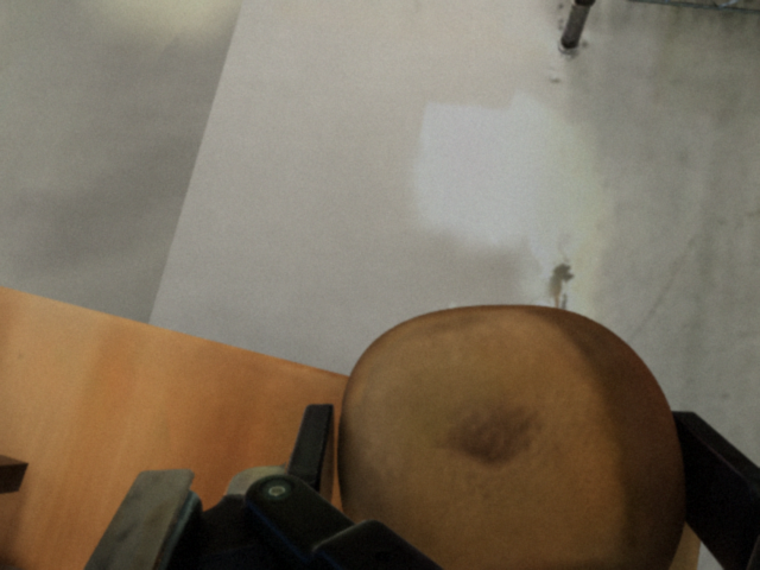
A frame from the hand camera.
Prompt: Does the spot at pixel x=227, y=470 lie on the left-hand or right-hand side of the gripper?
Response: left

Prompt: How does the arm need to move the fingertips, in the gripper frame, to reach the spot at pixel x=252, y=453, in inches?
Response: 2.7 left / 0.7 down / 0.4 forward

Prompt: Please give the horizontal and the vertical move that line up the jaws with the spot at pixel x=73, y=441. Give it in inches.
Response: 5.0 left / 0.7 down

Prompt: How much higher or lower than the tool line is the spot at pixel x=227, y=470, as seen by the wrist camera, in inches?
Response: 0.9 down

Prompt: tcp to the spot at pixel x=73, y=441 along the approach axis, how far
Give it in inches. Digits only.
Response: 0.7

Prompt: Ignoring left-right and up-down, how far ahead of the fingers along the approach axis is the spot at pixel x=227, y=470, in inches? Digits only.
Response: 0.4

